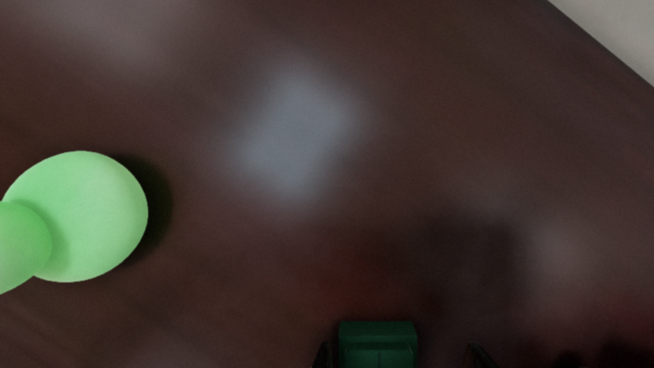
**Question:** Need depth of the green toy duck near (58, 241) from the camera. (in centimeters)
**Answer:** around 9.7 centimetres

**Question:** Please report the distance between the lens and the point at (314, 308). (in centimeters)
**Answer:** around 11.8 centimetres

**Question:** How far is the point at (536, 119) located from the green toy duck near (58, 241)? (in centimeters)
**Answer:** around 17.8 centimetres

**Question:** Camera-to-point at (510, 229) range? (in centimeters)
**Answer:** around 10.6 centimetres

